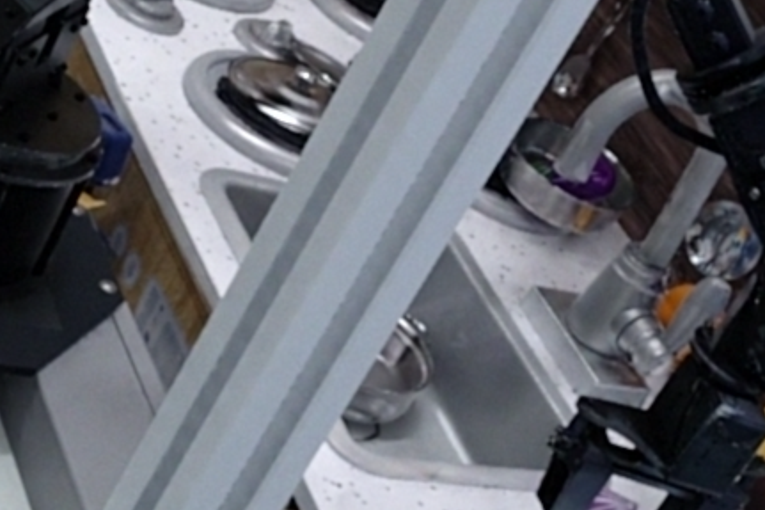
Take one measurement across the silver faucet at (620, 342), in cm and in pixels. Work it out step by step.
True span ≈ 7.6 cm
Edges: (592, 279), (646, 398)
Apparent span = √((646 - 592)² + (398 - 279)²) = 131 px
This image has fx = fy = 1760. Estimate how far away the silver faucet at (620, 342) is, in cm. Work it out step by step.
Distance from the camera = focal length · true span / apparent span = 1760 · 7.6 / 131 = 102.1 cm
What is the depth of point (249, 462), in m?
0.456
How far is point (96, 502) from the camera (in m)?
0.677
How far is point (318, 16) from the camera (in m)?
1.250
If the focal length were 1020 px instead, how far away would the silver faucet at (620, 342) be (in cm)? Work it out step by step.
Distance from the camera = focal length · true span / apparent span = 1020 · 7.6 / 131 = 59.2 cm
